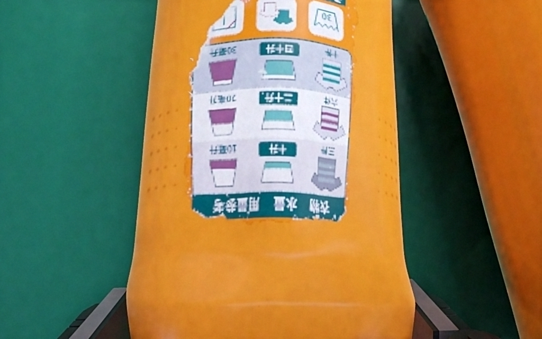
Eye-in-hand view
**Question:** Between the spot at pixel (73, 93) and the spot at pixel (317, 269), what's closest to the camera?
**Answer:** The spot at pixel (317, 269).

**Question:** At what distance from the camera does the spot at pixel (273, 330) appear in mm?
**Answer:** About 93 millimetres.

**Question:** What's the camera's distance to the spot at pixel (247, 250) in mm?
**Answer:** About 105 millimetres.

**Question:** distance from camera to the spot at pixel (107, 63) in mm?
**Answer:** About 194 millimetres.

